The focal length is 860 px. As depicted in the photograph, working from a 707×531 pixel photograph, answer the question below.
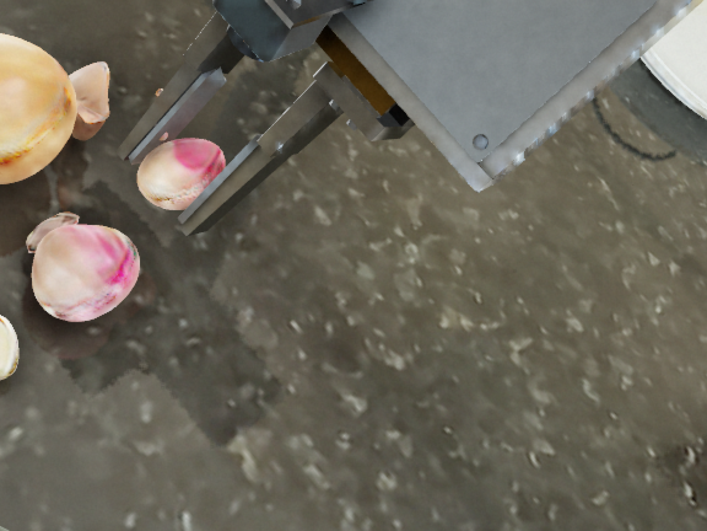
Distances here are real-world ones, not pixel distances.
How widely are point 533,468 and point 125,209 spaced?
20.0 cm

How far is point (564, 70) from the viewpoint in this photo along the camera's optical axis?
235 mm

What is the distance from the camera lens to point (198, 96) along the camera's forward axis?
29.1cm

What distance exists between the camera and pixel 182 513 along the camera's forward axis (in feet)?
0.965

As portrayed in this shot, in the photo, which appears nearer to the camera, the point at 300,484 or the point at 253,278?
the point at 300,484

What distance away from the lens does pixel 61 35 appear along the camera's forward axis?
36.7cm

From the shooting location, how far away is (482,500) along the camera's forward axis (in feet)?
1.143

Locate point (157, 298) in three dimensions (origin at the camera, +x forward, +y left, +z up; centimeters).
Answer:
(32.8, 7.5, -1.2)

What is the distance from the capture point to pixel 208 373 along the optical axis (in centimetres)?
32.3

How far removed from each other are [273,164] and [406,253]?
120mm

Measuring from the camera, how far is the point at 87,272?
0.287m

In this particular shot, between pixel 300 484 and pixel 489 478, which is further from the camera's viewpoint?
pixel 489 478

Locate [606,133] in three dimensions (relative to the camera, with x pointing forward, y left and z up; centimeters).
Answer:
(50.0, -14.6, 7.6)

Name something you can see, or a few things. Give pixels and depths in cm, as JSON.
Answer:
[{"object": "large pink garlic clove", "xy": [103, 257], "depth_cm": 28.8}, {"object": "white dish", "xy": [665, 78], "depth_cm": 52.3}, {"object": "small pink garlic clove", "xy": [173, 165], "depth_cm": 29.1}, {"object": "small vegetable skin", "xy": [93, 76], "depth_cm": 33.3}]

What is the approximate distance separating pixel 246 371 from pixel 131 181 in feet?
0.298

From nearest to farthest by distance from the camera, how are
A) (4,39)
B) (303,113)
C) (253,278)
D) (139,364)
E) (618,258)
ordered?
(303,113)
(4,39)
(139,364)
(253,278)
(618,258)

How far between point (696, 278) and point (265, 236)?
24.9cm

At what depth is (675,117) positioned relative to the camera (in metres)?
0.538
